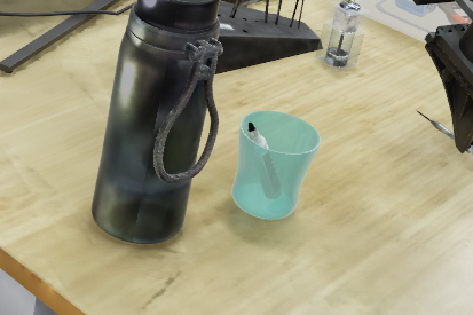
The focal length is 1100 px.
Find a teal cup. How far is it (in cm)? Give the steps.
Position in the image: (261, 186)
Endpoints: (252, 215), (286, 113)
Size in the image = √((286 − 252)² + (215 − 113)²) = 108 px
Actual size ≈ 10.3 cm
Distance from the camera = focal length × actual size / size in the image = 1100 × 10.3 / 108 = 104.9 cm
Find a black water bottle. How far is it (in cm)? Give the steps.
Position in the image: (158, 168)
Endpoints: (107, 118), (216, 137)
Size in the image = √((216 − 107)² + (137 − 118)²) = 111 px
Actual size ≈ 9.3 cm
Distance from the camera = focal length × actual size / size in the image = 1100 × 9.3 / 111 = 92.2 cm
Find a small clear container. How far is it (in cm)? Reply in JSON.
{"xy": [346, 25], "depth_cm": 131.8}
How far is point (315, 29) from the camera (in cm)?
144.8
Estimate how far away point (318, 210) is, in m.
1.059
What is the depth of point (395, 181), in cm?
113.4
